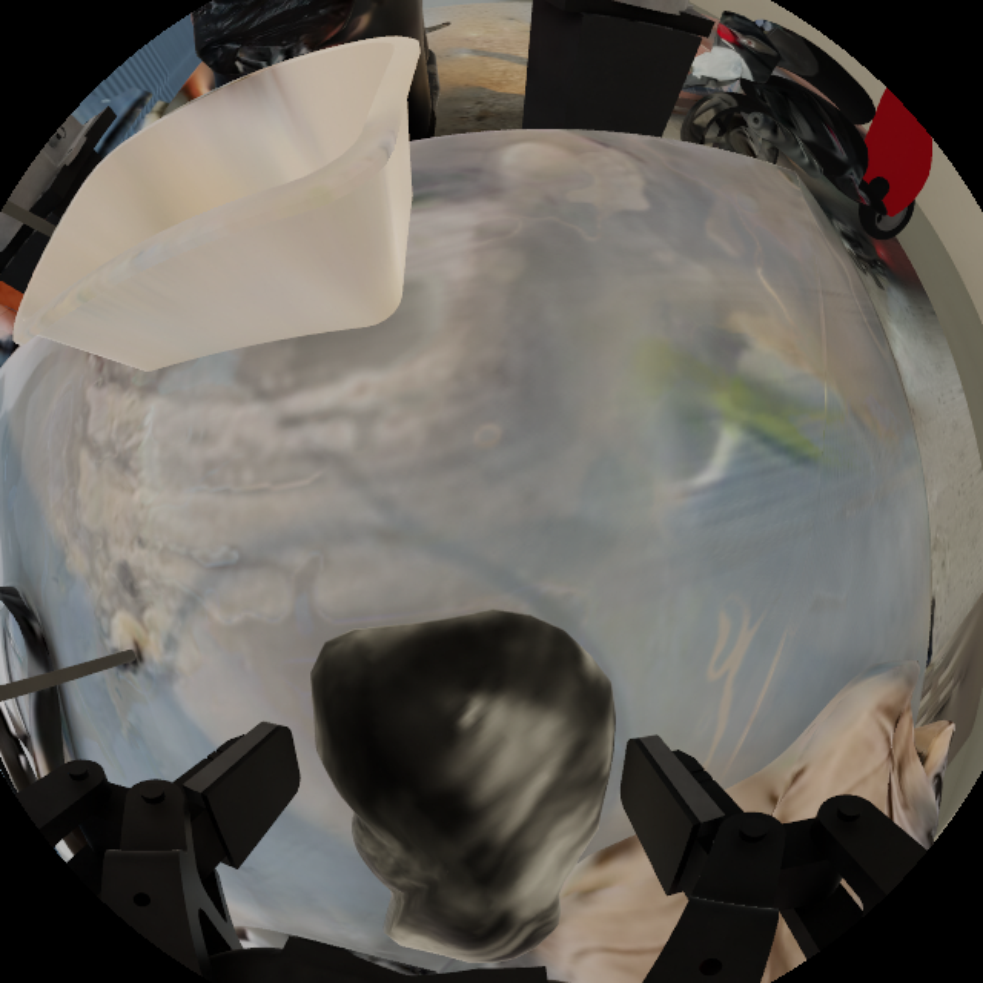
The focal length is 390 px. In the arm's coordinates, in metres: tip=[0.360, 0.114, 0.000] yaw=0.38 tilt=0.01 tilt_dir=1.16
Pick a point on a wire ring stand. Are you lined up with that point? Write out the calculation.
Wire ring stand: pixel (128, 655)
Where the gripper would land: (458, 742)
Gap right in the picture ≈ -0.129 m
Gap up in the picture ≈ 0.009 m
Picture right, in the arm's axes = (cos(yaw), sin(yaw)) = (cos(0.38), sin(0.38)) = (0.929, 0.371)
Picture up, in the arm's axes = (-sin(yaw), cos(yaw)) = (-0.371, 0.929)
Move = gap right × picture right + gap up × picture up = -0.129 × (0.929, 0.371) + 0.009 × (-0.371, 0.929) = (-0.123, -0.039) m
Goal = tip + move = (0.360, 0.114) + (-0.123, -0.039) = (0.237, 0.075) m
Length of the move = √((-0.123)² + (-0.039)²) = 0.129 m
Lined up (within 0.02 m)? 0.129 ≥ 0.02, so no
